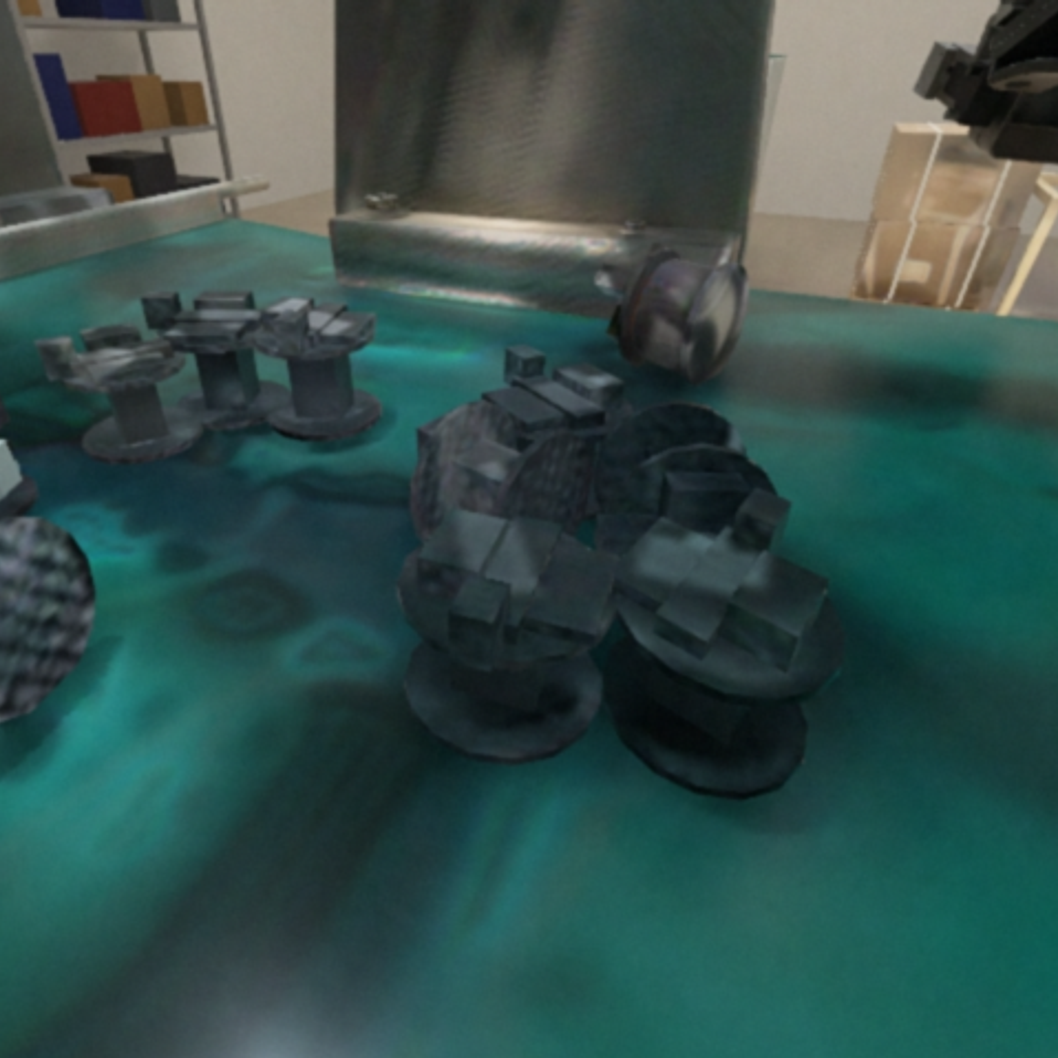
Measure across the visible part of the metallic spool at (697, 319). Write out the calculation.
Real size ≈ 3.7 cm
Opposite edges: (618, 300), (741, 330)
Size in the image = √((741 - 618)² + (330 - 300)²) = 127 px
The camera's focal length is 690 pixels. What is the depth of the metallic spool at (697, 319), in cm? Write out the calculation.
Distance from the camera = focal length · real size / size in the image = 690 · 3.7 / 127 = 20.1 cm
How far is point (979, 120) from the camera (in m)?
0.290
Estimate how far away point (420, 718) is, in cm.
9.7
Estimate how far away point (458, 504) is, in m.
0.124
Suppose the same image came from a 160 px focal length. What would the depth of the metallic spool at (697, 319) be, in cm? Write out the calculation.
Distance from the camera = focal length · real size / size in the image = 160 · 3.7 / 127 = 4.7 cm
